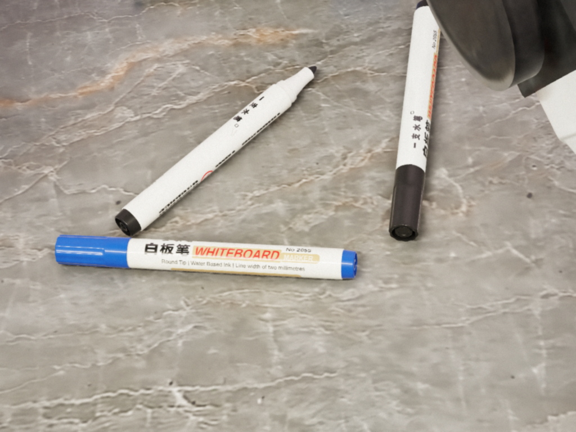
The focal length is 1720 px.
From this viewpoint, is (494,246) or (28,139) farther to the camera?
(28,139)

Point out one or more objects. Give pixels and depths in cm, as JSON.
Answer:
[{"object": "black pen cap", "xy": [414, 183], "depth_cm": 78.5}, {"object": "white pen", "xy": [185, 173], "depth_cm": 80.3}, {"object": "blue pen cap", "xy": [79, 250], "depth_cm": 78.5}]

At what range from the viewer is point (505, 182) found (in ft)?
2.612

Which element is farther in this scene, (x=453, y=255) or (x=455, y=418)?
(x=453, y=255)

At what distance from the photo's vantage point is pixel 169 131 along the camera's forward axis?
83.6 centimetres

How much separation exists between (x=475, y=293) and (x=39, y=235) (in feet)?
0.676

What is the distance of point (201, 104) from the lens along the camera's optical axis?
0.843 metres

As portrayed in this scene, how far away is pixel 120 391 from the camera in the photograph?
2.472 ft

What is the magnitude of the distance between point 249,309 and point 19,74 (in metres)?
0.190

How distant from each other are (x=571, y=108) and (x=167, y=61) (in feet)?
1.242

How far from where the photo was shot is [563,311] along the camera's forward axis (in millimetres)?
753

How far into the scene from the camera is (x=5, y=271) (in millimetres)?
798

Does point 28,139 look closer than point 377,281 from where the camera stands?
No

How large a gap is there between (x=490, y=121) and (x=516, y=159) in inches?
1.01

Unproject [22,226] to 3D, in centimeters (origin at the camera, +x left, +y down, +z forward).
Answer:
(12.5, 0.5, 81.2)

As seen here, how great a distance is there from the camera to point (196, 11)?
88.0 cm

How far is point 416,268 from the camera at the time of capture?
774 mm

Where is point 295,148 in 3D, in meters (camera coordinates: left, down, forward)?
(-0.004, -0.032, 0.821)
